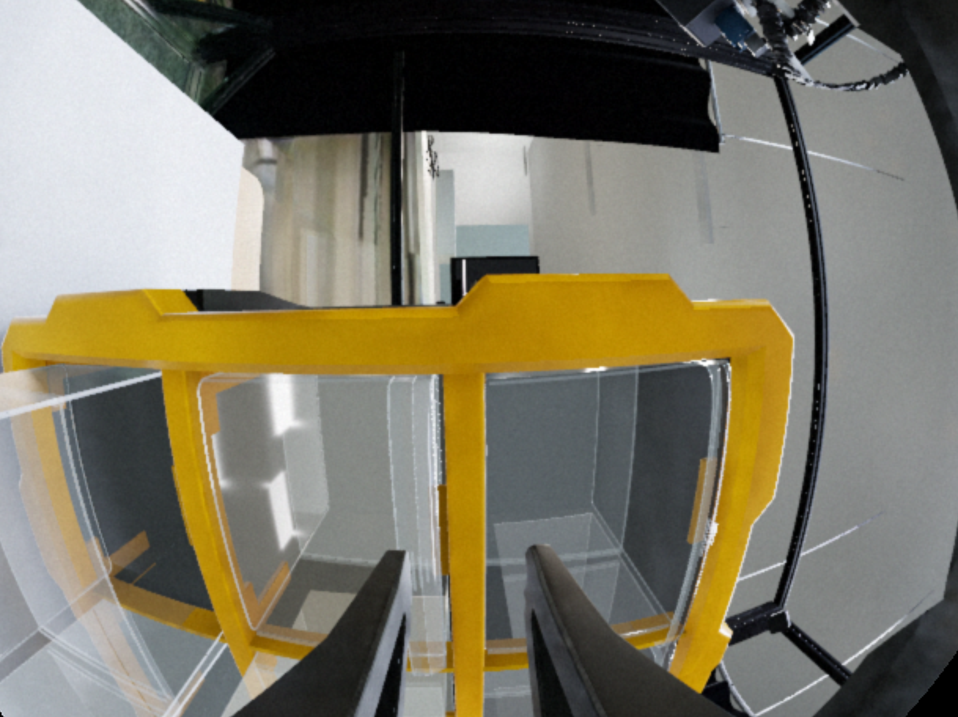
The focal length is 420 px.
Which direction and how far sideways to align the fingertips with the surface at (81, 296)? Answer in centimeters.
13.3 cm left.

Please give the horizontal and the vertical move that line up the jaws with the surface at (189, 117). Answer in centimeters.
21.4 cm left / 14.3 cm up.

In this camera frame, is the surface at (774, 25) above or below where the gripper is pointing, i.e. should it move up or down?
Up.

